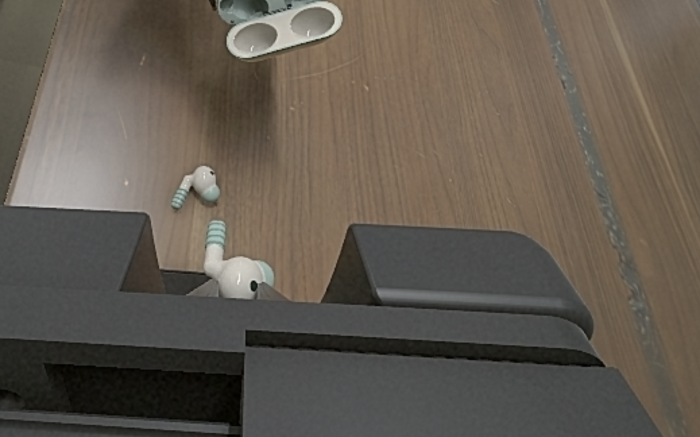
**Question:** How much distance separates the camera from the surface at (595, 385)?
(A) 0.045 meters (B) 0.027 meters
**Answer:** A

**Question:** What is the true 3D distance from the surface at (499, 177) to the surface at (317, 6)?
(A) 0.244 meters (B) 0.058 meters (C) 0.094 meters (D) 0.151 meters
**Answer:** A

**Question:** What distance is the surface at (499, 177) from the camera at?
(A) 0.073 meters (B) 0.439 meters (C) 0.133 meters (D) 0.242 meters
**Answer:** B

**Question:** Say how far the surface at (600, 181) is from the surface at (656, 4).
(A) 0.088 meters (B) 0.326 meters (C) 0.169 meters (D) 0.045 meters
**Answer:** B

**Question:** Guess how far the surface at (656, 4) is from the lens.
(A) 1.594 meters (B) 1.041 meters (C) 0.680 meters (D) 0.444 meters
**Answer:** C

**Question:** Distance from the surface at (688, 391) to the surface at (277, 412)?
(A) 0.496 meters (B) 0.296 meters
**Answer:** A

